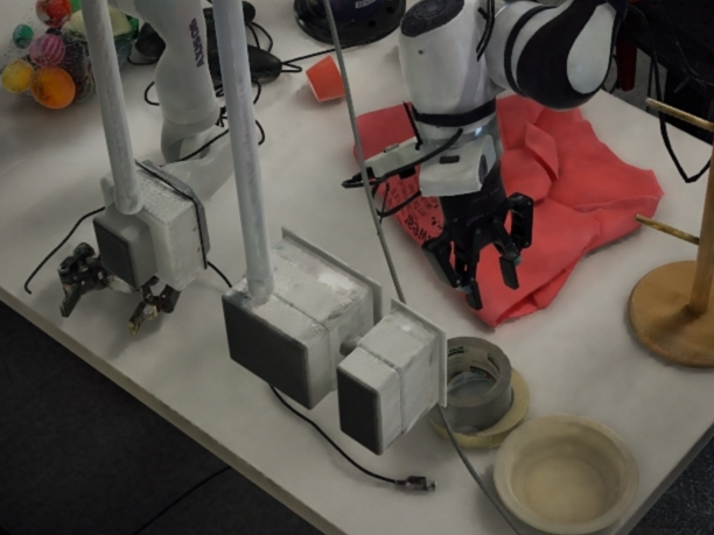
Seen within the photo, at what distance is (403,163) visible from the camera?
1.853 m

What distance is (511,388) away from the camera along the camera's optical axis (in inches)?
76.80

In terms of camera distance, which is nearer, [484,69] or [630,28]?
[484,69]

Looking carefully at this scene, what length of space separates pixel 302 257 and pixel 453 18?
0.964 feet

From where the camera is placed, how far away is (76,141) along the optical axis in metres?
2.293

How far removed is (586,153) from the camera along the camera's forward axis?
222.0cm

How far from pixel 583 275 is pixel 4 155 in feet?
2.611

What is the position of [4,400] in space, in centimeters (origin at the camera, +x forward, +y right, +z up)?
(293.4, -61.2, -23.1)

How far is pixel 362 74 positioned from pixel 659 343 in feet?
2.029

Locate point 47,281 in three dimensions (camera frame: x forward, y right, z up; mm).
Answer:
(2125, -389, -18)

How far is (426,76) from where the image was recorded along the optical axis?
1.729 meters

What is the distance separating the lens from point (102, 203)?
2212 millimetres

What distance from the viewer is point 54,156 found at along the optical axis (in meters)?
2.275

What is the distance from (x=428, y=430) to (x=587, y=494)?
0.647 ft

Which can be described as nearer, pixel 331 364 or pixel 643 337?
pixel 331 364

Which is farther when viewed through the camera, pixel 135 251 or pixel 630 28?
pixel 630 28

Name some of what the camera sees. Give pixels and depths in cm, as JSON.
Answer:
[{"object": "wooden mug tree", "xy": [693, 304], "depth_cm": 201.8}, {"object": "red toy cup", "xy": [330, 86], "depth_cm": 229.3}, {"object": "cream bowl", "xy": [578, 467], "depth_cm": 190.1}]

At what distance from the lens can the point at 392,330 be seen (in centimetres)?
156.9
